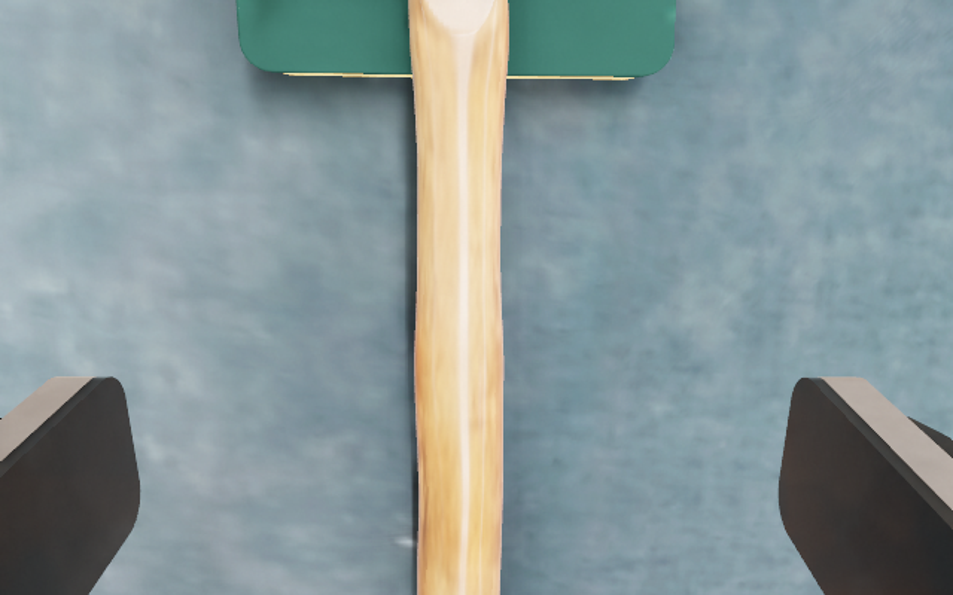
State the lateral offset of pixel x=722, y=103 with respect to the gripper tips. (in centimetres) right by 7.5 cm
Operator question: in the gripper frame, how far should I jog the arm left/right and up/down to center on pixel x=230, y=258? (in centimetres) left by 7.4 cm, down by 1.7 cm
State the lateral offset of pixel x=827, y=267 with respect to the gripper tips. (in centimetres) right by 11.1 cm
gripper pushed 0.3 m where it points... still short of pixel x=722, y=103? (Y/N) N
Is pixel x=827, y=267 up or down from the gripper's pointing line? down
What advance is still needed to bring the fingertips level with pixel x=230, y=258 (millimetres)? 136 mm
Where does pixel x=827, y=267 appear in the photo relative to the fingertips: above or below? above
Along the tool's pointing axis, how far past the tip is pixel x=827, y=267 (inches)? 5.3 in
